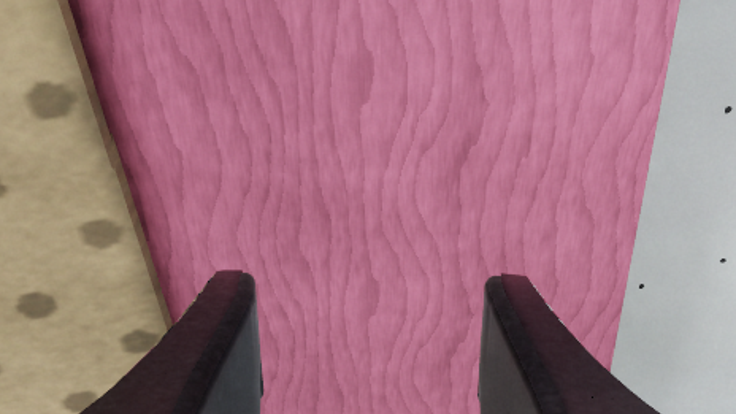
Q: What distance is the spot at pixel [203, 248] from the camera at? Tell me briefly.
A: 23.4 centimetres.
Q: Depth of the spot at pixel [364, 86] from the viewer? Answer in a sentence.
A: That's 20.5 centimetres.
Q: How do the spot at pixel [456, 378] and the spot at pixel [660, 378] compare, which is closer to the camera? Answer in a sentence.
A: The spot at pixel [456, 378] is in front.
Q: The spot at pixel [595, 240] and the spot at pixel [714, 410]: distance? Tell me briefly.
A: Straight line: 26.3 centimetres.
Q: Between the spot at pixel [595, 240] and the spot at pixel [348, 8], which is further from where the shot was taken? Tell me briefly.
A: the spot at pixel [595, 240]
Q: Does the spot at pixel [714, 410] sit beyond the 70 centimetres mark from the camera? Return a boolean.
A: False
